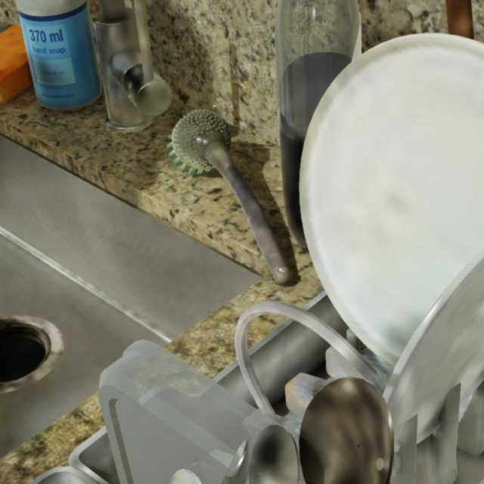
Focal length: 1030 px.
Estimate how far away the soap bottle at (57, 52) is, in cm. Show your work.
True size: about 6.3 cm
Edges: (28, 57), (95, 46)
Size in pixels = sqrt((95 - 28)^2 + (57 - 46)^2) = 68 px
Depth = focal length * true size / size in pixels = 1030 * 6.3 / 68 = 95.4 cm
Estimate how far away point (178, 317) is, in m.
0.92
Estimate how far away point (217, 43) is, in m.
0.90
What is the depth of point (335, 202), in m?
0.61
